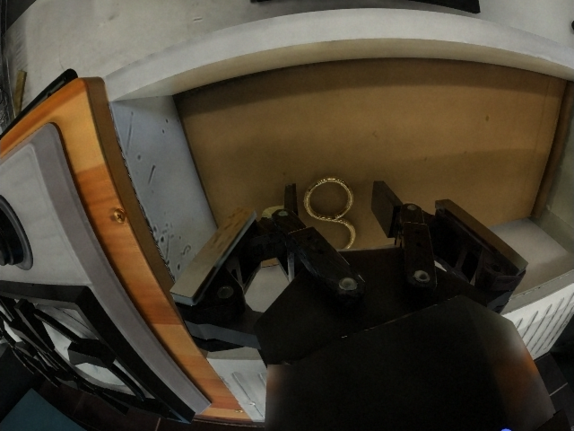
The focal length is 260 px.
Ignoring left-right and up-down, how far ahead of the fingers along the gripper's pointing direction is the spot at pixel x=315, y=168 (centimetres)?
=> 1.0 cm
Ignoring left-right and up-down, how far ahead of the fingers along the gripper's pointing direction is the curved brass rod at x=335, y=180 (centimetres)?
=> 0.7 cm
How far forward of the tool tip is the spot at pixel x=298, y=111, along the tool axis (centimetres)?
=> 0.8 cm
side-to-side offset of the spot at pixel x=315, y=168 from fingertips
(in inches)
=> 0.5 in to the left
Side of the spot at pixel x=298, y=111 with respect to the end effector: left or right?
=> left
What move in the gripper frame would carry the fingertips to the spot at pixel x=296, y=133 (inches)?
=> 1.0 in to the left, then 1.5 in up, then 0.4 in forward
